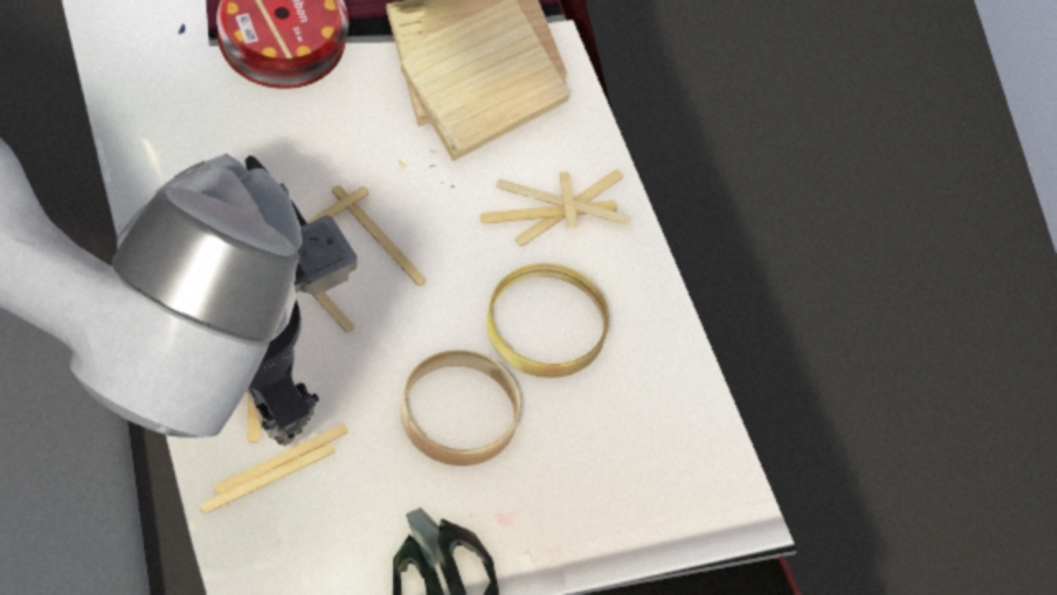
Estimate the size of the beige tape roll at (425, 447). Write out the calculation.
True size: about 9.2 cm
Edges: (401, 408), (520, 408)
Size in pixels = 520 - 401 = 119 px
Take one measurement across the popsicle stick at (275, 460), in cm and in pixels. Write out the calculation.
True size: about 11.2 cm
Edges: (216, 490), (346, 427)
Size in pixels = sqrt((346 - 216)^2 + (490 - 427)^2) = 144 px
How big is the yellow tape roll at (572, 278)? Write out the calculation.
True size: about 9.7 cm
Edges: (487, 320), (609, 320)
Size in pixels = 609 - 487 = 122 px
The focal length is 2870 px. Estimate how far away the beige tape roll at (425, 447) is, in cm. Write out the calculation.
Distance = focal length * true size / size in pixels = 2870 * 9.2 / 119 = 221.9 cm
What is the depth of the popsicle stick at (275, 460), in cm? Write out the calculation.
Distance = focal length * true size / size in pixels = 2870 * 11.2 / 144 = 223.2 cm
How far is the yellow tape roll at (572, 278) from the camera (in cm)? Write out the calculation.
Distance = focal length * true size / size in pixels = 2870 * 9.7 / 122 = 228.2 cm
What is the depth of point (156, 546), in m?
2.90
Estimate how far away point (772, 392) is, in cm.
307.4
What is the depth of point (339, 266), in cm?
191.9
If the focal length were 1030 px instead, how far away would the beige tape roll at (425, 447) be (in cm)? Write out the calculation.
Distance = focal length * true size / size in pixels = 1030 * 9.2 / 119 = 79.6 cm
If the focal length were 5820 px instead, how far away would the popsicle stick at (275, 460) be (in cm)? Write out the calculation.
Distance = focal length * true size / size in pixels = 5820 * 11.2 / 144 = 452.7 cm
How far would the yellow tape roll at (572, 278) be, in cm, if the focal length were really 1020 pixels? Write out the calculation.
Distance = focal length * true size / size in pixels = 1020 * 9.7 / 122 = 81.1 cm
